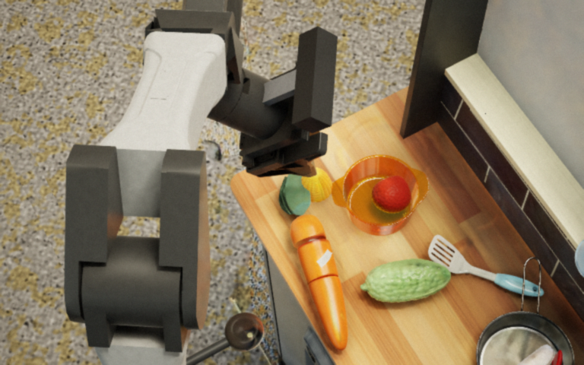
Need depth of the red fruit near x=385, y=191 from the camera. About 1098 mm
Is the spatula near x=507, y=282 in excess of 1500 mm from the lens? No
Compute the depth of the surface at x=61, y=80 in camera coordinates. About 1856 mm
